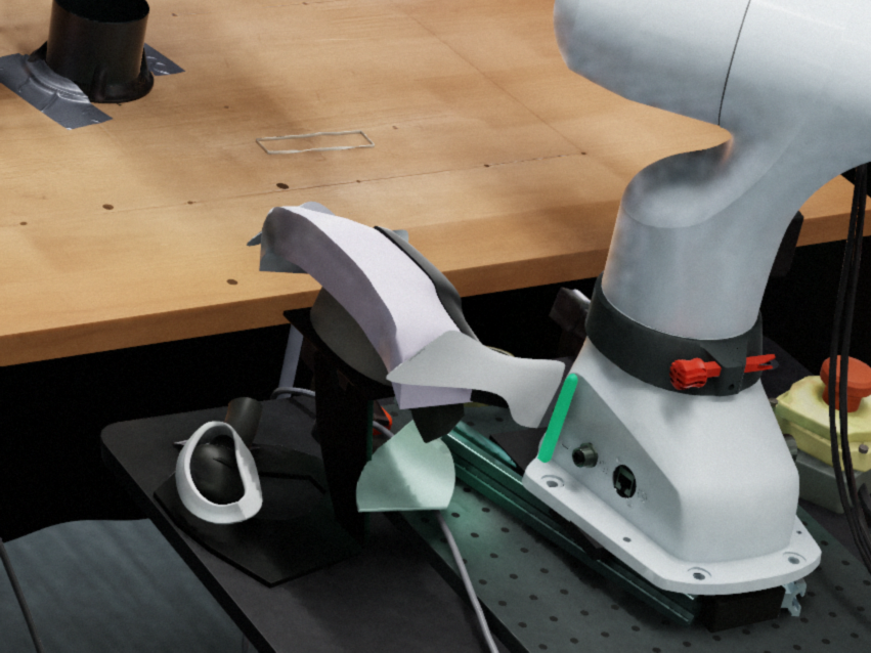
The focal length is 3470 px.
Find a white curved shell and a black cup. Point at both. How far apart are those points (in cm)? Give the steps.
White curved shell: pixel (412, 312), depth ~ 223.3 cm
Black cup: pixel (103, 67), depth ~ 282.9 cm
Difference in the image plane ~ 33.2 cm
Depth difference = 282.9 - 223.3 = 59.6 cm
Total distance = sqrt(difference in the image plane**2 + depth difference**2) = sqrt(33.2**2 + 59.6**2) = 68.2 cm
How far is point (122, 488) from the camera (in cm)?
384.8
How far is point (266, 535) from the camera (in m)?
2.348
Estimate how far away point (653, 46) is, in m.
2.260
